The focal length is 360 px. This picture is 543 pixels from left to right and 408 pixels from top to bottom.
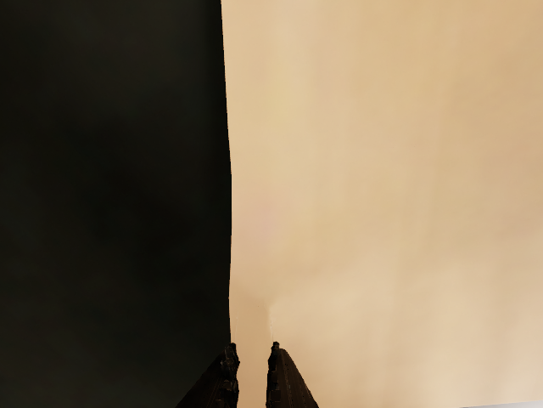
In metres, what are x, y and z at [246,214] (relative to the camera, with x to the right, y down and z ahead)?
(-0.006, 0.002, 0.084)

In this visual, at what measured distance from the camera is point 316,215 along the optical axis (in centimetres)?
8.5

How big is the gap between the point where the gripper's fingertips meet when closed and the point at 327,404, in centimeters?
2.9

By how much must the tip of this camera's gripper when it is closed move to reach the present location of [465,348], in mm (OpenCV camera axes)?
(58, -2, 8)

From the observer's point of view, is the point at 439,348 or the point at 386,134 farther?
the point at 439,348

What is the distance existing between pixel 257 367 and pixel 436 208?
0.180ft

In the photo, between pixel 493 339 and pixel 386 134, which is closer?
pixel 386 134

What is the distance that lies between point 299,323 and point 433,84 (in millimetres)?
64

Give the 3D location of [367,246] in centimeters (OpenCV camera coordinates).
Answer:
(2.4, 1.0, 8.8)

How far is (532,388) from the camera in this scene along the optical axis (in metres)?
0.11

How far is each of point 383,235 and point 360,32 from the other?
1.79 inches

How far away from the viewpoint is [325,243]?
8.7 cm

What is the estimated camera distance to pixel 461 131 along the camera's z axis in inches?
3.11

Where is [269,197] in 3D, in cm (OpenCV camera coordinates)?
(0.0, -0.1, 8.3)

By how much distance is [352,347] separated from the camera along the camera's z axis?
9.9cm

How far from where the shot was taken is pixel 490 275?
9.2cm

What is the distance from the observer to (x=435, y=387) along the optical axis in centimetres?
10.6

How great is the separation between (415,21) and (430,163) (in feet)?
0.10

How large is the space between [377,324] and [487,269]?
0.03 m

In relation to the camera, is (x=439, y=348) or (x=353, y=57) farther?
(x=439, y=348)

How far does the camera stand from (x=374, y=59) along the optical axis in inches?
2.89

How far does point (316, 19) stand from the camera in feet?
0.23

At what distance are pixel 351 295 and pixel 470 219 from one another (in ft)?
0.11
